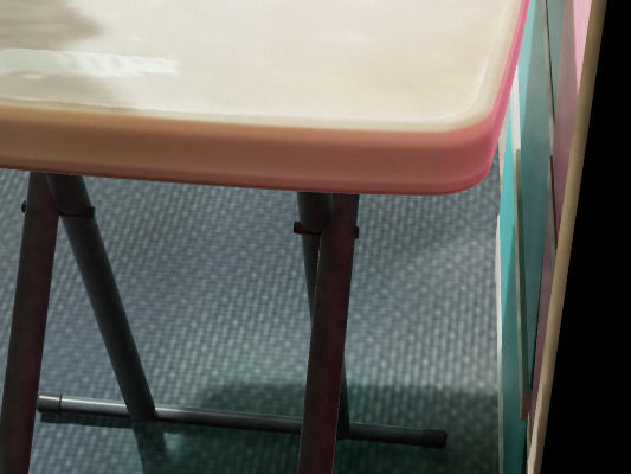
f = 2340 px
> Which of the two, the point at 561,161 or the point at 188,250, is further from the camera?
The point at 188,250
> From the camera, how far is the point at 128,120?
1.31 meters
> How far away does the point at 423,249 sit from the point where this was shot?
2.61 meters
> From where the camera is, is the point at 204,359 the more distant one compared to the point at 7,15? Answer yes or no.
Yes
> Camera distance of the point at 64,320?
2.45 meters
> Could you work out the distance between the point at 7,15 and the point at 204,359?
1.03 meters
